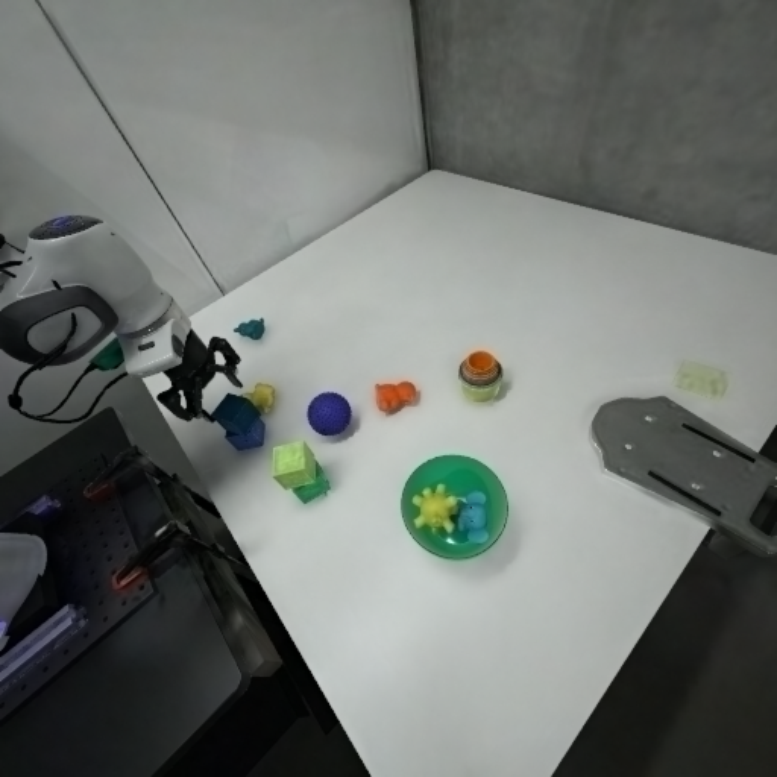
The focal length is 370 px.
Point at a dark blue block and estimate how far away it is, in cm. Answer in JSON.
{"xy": [232, 421], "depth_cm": 67.1}
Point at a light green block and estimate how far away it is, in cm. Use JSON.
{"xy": [290, 460], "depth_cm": 59.7}
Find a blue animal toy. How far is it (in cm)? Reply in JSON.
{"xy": [465, 519], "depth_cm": 56.2}
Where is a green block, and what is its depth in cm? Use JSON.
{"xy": [299, 492], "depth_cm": 63.0}
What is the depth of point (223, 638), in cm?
45.1
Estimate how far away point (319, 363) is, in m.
0.876
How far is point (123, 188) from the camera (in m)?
0.852
